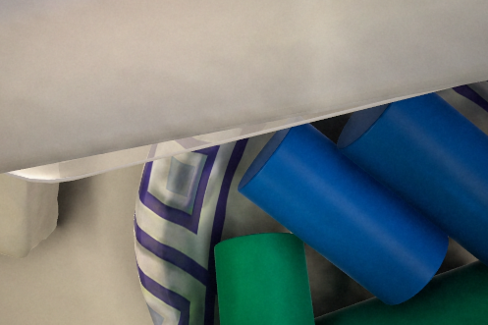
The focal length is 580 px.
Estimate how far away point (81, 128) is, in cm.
7.2
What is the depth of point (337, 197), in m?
0.163
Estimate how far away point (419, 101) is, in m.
0.154
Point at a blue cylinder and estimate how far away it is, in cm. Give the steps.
Location: (355, 228)
Edges: (262, 148), (431, 277)
Span in the image = sqrt((431 - 262)^2 + (277 - 148)^2) = 213 px
Physical span ≈ 6.2 cm
Distance = focal length * physical span / span in the image = 580 * 6.2 / 213 = 16.9 cm
